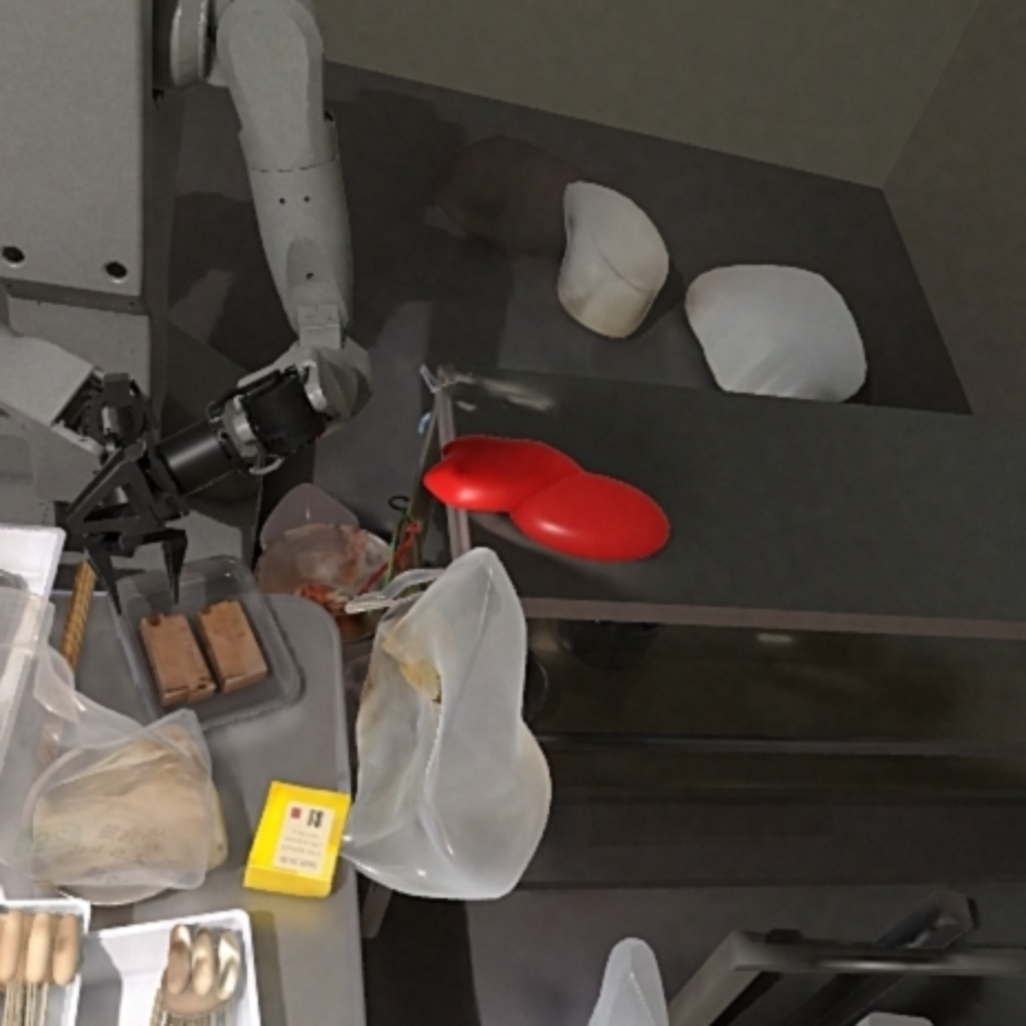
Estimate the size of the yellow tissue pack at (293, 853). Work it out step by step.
Actual size: about 11.2 cm
Edges: (285, 893), (309, 787)
Size in pixels = sqrt((309 - 285)^2 + (893 - 787)^2) = 109 px
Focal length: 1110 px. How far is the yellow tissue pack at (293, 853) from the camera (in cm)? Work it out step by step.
Distance = focal length * actual size / size in pixels = 1110 * 11.2 / 109 = 114.1 cm
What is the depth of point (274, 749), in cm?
132.6
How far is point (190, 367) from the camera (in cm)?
193.6
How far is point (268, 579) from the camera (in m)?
1.95
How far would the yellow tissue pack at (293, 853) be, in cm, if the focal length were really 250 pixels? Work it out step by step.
Distance = focal length * actual size / size in pixels = 250 * 11.2 / 109 = 25.7 cm
